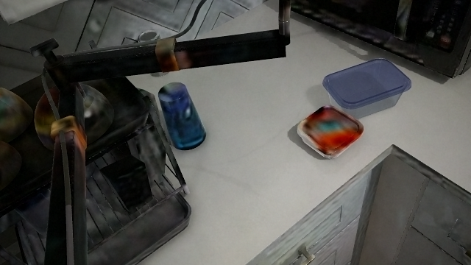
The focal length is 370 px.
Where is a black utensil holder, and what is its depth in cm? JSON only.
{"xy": [134, 172], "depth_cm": 61.4}
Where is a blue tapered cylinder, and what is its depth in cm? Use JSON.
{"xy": [181, 128], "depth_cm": 75.6}
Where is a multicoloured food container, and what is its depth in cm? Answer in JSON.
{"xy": [341, 128], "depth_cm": 73.5}
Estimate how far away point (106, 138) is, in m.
0.510
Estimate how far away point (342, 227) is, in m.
0.863
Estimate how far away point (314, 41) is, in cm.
100.2
